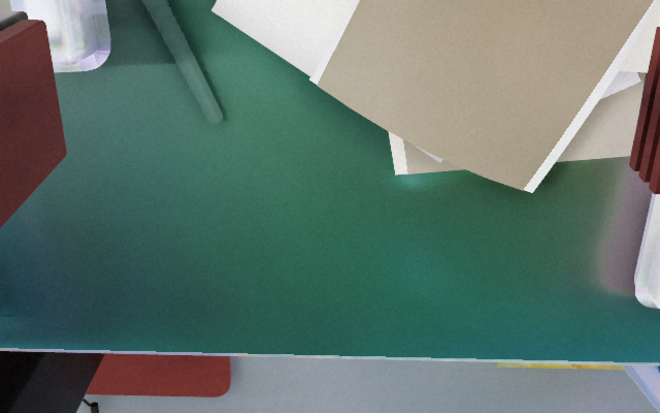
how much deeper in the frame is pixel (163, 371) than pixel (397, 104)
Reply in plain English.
94.0 cm farther.
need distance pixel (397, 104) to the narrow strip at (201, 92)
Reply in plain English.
Close to 7.3 cm.
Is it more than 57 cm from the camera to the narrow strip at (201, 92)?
No
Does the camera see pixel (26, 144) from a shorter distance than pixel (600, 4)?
Yes
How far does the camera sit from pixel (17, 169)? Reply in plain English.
It's 9.7 cm away.
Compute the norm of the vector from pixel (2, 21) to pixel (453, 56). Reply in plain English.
About 17.5 cm.
